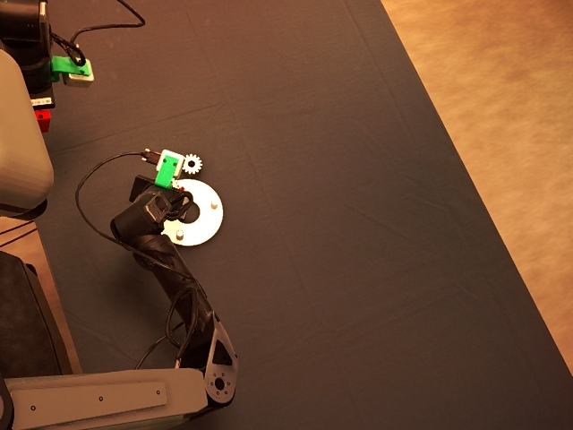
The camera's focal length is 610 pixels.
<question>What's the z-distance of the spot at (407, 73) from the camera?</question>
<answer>1.42 metres</answer>
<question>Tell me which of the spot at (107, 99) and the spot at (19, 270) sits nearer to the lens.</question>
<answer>the spot at (107, 99)</answer>
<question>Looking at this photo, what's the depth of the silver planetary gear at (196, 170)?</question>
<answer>1.23 metres</answer>
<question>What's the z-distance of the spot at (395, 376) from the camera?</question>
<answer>1.20 metres</answer>
